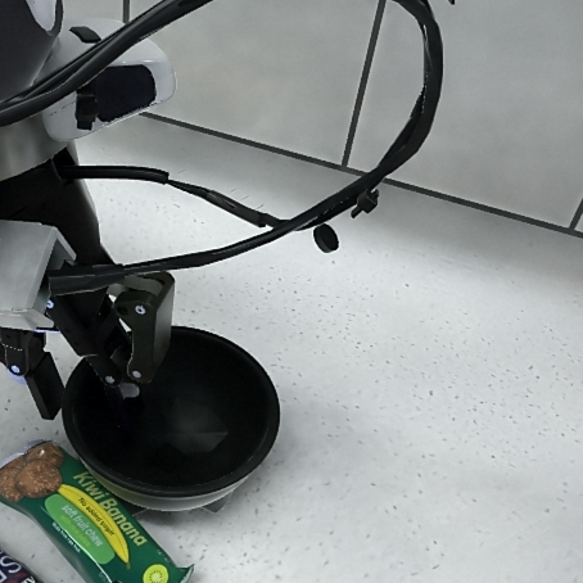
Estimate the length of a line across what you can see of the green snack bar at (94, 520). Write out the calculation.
True size ≈ 4.3 cm
Opposite edges: (61, 555), (116, 498)
Size in pixels = √((116 − 61)² + (555 − 498)²) = 79 px
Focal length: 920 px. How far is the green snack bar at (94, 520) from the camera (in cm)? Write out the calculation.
Distance = focal length × true size / size in pixels = 920 × 4.3 / 79 = 50.1 cm
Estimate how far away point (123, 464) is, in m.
0.54
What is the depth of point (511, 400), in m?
0.65
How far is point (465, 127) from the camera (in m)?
0.74
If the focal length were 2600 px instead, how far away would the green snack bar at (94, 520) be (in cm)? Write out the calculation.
Distance = focal length × true size / size in pixels = 2600 × 4.3 / 79 = 141.5 cm
